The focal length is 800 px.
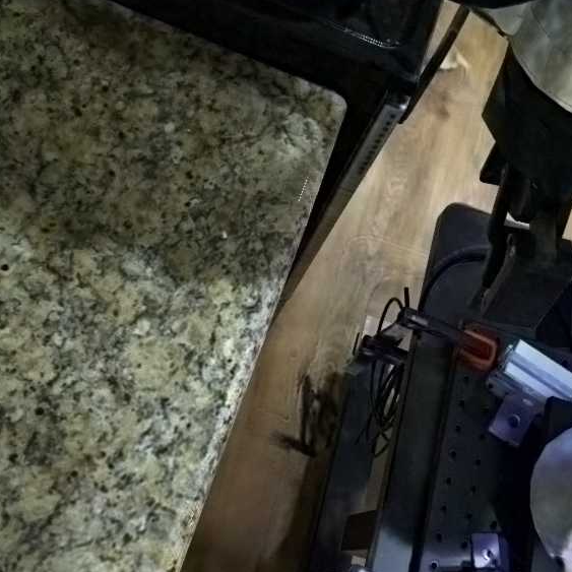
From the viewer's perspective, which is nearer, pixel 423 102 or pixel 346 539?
pixel 346 539

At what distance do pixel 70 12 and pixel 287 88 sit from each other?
21.7 cm

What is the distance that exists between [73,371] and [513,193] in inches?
15.61

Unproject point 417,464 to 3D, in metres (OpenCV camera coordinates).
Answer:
(0.127, 0.171, 0.794)

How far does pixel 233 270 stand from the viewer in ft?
2.30

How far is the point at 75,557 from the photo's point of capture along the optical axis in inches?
24.08

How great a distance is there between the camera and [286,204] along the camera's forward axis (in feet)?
2.39

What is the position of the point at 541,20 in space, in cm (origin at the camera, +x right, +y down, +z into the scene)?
(9.4, -9.8, 28.5)

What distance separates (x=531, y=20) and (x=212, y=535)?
1.36 m

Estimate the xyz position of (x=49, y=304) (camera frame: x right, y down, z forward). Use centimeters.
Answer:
(-19.1, 1.3, 66.3)

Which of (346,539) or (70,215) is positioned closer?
(70,215)

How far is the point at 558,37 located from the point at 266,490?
53.92 inches

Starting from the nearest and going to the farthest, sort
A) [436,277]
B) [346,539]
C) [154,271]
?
[154,271]
[436,277]
[346,539]

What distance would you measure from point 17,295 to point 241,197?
20.5 centimetres

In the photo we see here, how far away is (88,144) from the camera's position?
2.335 ft

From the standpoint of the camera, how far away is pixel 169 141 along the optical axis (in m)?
0.73

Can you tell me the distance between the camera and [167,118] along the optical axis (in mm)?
733

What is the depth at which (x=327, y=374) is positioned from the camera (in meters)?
1.65

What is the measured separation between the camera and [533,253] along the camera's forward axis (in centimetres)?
35.1

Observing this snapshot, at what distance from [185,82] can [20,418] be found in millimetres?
330

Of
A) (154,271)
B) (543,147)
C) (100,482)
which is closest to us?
(543,147)

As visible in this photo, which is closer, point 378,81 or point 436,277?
point 378,81

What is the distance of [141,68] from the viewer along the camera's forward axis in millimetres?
745
